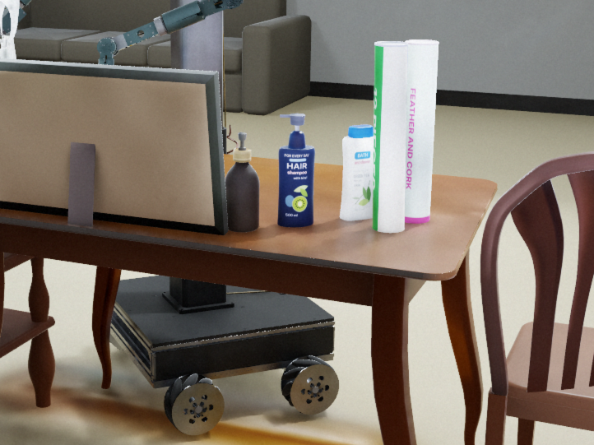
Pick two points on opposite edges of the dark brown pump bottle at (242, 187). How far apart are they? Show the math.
Actual size ≈ 21.2 cm
Endpoints: (242, 132), (242, 232)
Apparent size = 232 - 132 = 100 px
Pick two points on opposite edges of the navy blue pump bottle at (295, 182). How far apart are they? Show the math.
Actual size ≈ 24.6 cm
Endpoints: (295, 227), (297, 113)
Apparent size = √((297 - 295)² + (227 - 113)²) = 114 px
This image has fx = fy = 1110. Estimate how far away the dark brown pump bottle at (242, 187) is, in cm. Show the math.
Distance from the camera = focal length × actual size / apparent size = 1110 × 21.2 / 100 = 235.3 cm
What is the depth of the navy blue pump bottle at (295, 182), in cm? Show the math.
Distance from the camera = focal length × actual size / apparent size = 1110 × 24.6 / 114 = 239.5 cm
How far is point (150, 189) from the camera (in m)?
2.354
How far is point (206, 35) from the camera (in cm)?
310.3
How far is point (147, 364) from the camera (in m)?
3.129
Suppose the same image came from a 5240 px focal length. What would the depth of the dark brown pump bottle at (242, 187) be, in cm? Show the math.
Distance from the camera = focal length × actual size / apparent size = 5240 × 21.2 / 100 = 1110.9 cm
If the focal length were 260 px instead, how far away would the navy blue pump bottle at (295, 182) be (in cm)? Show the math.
Distance from the camera = focal length × actual size / apparent size = 260 × 24.6 / 114 = 56.1 cm
